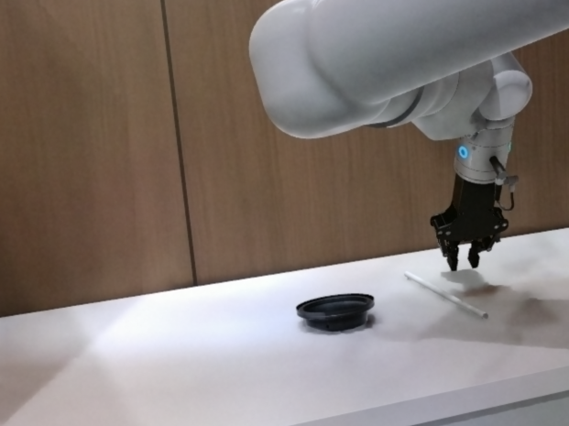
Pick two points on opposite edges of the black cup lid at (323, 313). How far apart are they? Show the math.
Physical span ≈ 7.8 cm
Endpoints: (298, 316), (368, 309)
Span in the image = √((368 - 298)² + (316 - 309)²) = 70 px
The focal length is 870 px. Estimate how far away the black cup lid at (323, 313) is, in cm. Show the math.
Depth = focal length × physical span / span in the image = 870 × 7.8 / 70 = 96.9 cm
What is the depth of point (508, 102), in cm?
86.6
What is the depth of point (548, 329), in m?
0.909
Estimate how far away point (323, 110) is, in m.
0.584
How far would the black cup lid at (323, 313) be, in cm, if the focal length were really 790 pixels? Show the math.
Depth = focal length × physical span / span in the image = 790 × 7.8 / 70 = 88.0 cm
